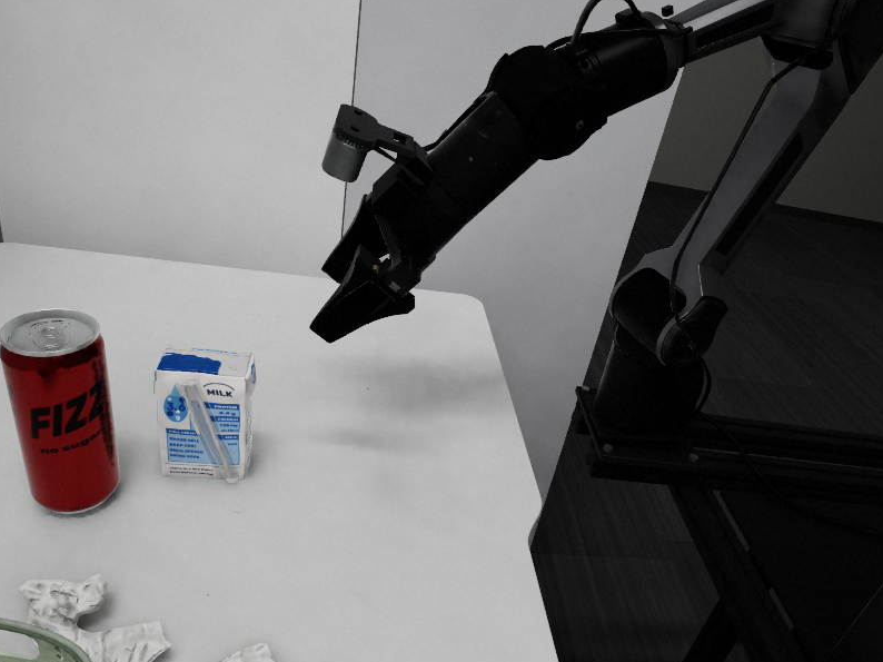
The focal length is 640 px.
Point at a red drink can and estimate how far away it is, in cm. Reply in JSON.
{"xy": [73, 431], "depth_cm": 42.9}
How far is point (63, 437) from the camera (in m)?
0.428
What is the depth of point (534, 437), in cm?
111.5
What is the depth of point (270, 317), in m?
0.748
